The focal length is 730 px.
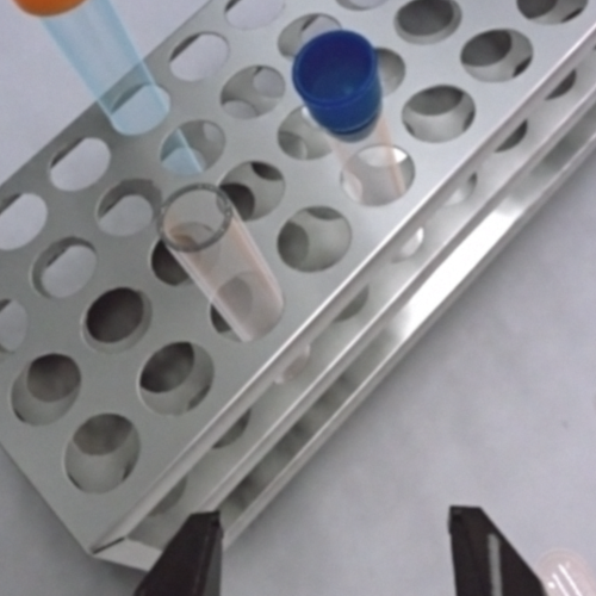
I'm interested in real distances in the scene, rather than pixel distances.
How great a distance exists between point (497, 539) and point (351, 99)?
0.257 ft

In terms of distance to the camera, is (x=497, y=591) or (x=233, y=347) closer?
(x=497, y=591)

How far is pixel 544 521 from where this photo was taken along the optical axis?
0.21 meters

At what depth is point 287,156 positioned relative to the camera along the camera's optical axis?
0.627 ft

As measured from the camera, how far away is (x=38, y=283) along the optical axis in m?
0.23

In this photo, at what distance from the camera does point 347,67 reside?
0.473ft

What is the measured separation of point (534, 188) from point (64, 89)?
0.21 m

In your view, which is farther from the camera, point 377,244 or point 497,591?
point 377,244

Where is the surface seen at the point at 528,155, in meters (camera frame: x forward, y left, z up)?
(0.209, -0.066, 0.041)

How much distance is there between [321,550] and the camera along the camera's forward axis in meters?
0.22

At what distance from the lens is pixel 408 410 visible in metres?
0.23

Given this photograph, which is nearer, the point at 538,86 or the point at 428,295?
the point at 538,86

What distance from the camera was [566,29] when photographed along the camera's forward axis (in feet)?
0.62

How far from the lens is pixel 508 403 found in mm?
224

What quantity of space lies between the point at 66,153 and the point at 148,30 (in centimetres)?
14.1

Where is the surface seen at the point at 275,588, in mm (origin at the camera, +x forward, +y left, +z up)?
(215, 7, -86)
